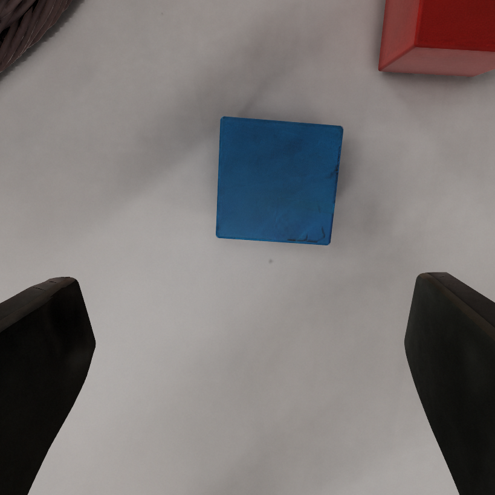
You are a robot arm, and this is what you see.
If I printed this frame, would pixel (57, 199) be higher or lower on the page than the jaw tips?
higher

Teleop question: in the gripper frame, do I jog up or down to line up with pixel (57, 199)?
down

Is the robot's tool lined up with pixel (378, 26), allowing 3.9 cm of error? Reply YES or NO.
NO

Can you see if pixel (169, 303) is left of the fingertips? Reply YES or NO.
YES

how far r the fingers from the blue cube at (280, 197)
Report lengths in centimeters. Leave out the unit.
8.3

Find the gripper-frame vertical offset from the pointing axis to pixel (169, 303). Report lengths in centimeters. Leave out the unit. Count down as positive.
7.9

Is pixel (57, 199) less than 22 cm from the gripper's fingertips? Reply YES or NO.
YES

